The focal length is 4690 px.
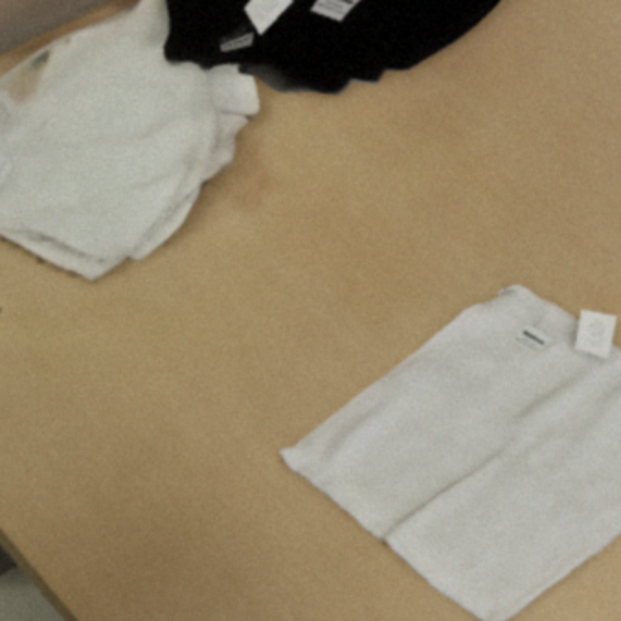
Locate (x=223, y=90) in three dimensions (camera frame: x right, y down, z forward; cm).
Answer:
(-8.6, -21.5, 460.0)

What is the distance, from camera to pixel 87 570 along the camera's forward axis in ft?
13.766

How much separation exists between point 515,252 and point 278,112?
0.323 metres

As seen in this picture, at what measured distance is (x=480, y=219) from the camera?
175.48 inches

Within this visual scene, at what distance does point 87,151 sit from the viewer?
177.77 inches

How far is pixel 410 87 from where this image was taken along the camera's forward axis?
4.606 m

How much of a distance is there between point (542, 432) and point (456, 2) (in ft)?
1.928

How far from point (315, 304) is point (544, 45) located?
0.408 metres

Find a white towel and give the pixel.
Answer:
[112,177]

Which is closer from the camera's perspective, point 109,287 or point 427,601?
point 427,601

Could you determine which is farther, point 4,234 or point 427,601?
point 4,234

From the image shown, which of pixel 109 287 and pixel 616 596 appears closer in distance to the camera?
pixel 616 596

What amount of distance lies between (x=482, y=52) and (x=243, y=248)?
34.4 centimetres

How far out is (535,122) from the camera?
14.915ft

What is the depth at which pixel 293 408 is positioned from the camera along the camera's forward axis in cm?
430.8

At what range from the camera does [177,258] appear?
4.473 m

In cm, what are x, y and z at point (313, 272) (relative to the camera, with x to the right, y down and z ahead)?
(0.3, -3.6, 443.4)

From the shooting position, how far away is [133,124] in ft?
14.904
